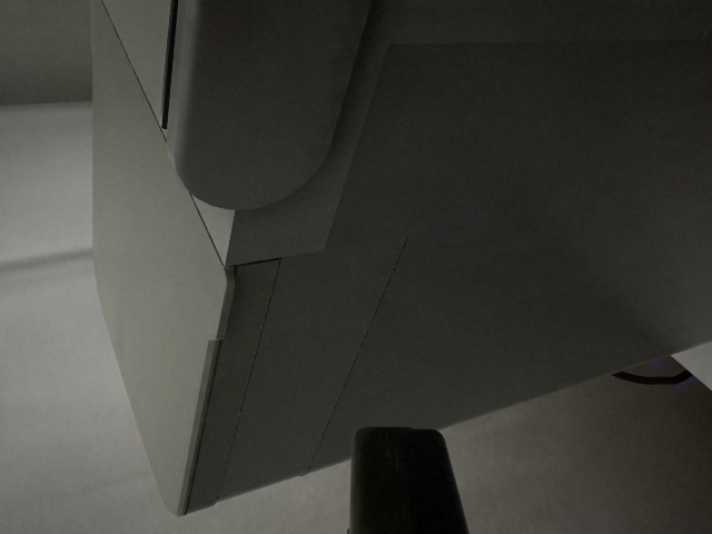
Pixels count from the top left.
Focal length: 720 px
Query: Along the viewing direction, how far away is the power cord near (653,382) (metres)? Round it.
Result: It's roughly 0.50 m from the lens.
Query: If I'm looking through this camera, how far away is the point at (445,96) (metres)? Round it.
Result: 0.13 m or so.
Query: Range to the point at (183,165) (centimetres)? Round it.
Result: Maybe 11 cm.
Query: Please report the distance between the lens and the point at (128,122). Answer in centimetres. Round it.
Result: 18 cm from the camera.
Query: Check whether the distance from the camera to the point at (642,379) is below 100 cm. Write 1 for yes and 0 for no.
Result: 1
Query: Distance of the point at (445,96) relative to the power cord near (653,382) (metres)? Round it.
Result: Close to 0.43 m.
